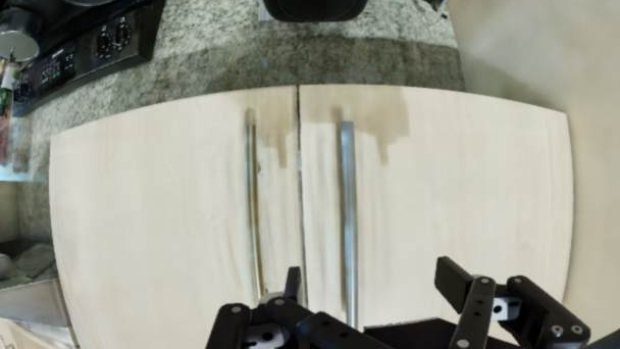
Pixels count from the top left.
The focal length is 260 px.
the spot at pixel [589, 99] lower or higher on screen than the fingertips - higher
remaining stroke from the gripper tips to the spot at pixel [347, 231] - 2.7 in
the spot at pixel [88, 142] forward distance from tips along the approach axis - 4.5 in
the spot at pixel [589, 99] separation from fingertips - 15.9 in
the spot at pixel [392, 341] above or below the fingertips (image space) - below
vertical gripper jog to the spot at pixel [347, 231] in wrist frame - 0.2 in up
